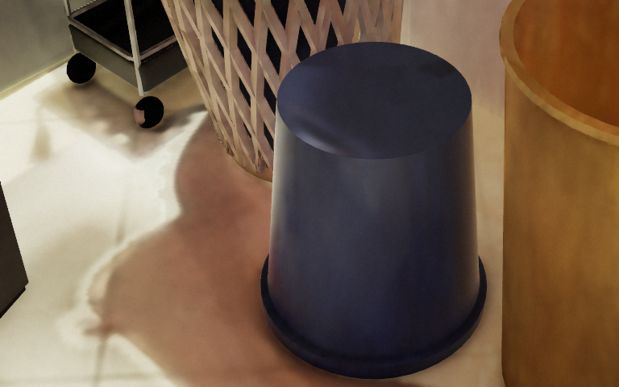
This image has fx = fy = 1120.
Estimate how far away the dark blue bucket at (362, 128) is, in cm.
127.0
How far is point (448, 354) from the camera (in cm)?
130.2
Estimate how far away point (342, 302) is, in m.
1.239
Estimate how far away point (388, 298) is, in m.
1.227
